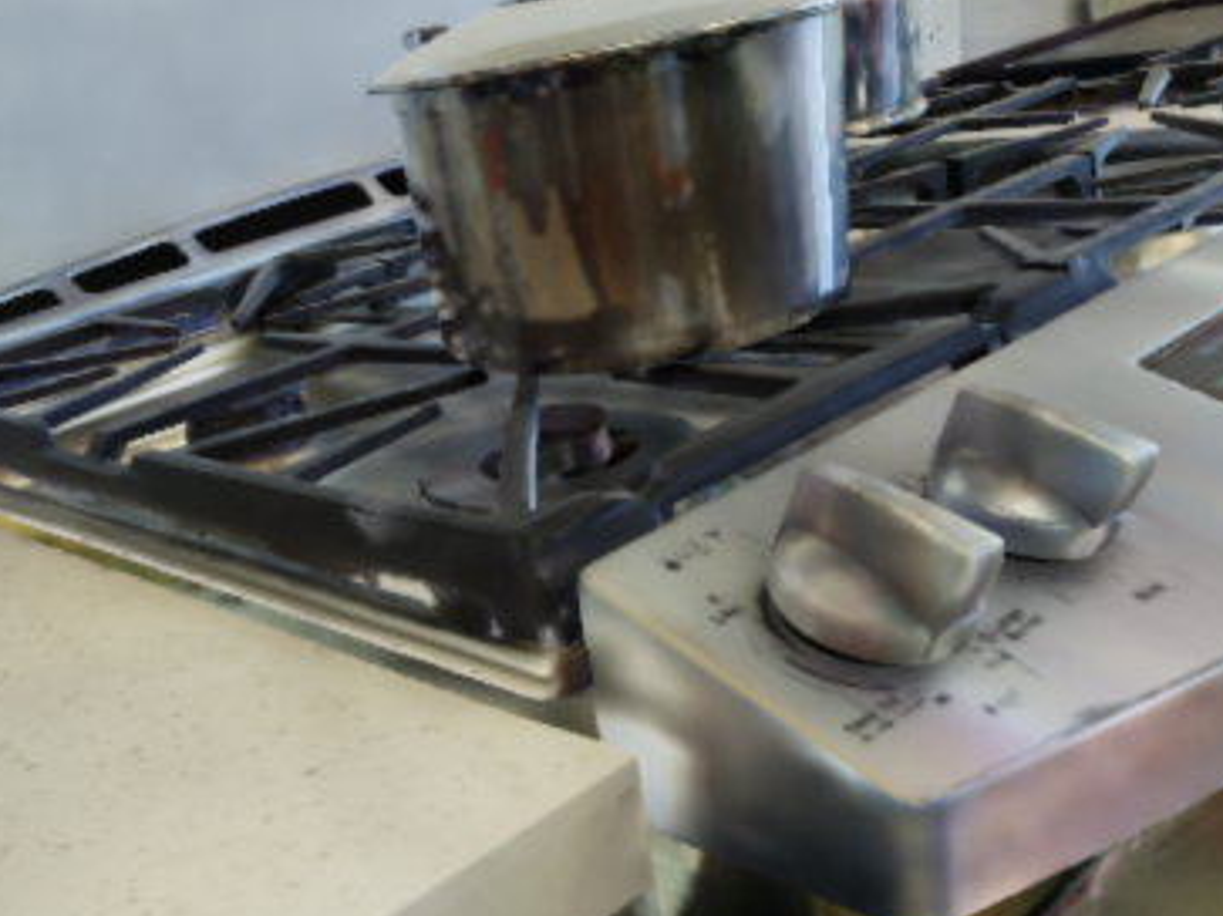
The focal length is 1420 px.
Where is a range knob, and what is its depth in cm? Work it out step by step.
Position in the image: (1002, 479)
Edges: (937, 442), (1125, 517)
Apparent size = √((1125 - 937)² + (517 - 442)²) = 202 px
Real size ≈ 5.2 cm
Depth = focal length × real size / apparent size = 1420 × 5.2 / 202 = 36.6 cm
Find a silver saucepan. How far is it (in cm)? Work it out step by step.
Position in the image: (705, 250)
Edges: (425, 253), (845, 162)
Apparent size = √((845 - 425)² + (253 - 162)²) = 430 px
Real size ≈ 14.9 cm
Depth = focal length × real size / apparent size = 1420 × 14.9 / 430 = 49.2 cm
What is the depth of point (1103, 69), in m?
1.107
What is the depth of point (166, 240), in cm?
89.2
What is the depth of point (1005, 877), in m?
0.331
